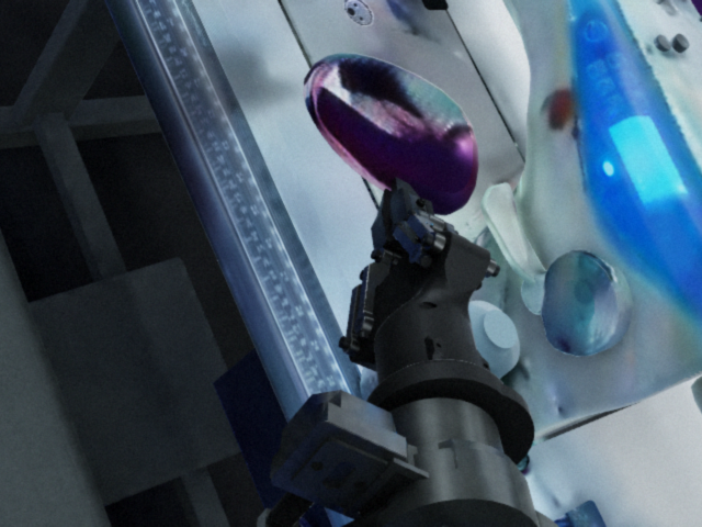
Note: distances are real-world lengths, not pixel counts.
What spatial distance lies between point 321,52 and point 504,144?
0.176m

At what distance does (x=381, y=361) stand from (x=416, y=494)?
9.9cm

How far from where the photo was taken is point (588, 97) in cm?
66.1

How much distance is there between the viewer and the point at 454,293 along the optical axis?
20.40 inches

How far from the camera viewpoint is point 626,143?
0.646 meters

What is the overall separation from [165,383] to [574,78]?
806 mm

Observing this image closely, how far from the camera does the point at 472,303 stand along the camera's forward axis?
25.46 inches

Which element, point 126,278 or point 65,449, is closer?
point 65,449

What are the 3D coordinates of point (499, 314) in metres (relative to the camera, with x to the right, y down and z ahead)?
(0.088, 0.030, 0.639)

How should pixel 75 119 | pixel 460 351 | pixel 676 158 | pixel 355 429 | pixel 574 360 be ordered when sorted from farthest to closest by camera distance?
pixel 75 119 > pixel 574 360 > pixel 676 158 > pixel 460 351 > pixel 355 429

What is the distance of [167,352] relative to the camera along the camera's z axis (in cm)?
135.1

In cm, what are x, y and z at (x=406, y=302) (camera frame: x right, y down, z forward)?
(2.7, 1.9, 51.8)

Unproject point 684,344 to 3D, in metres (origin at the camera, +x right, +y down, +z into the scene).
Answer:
(0.197, 0.048, 0.630)

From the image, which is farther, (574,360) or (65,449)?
(65,449)

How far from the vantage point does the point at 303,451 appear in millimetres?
416

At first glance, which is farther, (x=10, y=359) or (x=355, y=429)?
(x=10, y=359)

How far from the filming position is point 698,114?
652 millimetres

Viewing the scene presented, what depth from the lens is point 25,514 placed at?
1.019m

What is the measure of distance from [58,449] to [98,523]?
0.082 metres

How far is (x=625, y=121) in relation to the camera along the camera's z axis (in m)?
0.648

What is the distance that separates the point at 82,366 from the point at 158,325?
106 mm

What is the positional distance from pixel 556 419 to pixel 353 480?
34.0 cm

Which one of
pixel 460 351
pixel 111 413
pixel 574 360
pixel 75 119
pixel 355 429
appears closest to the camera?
pixel 355 429
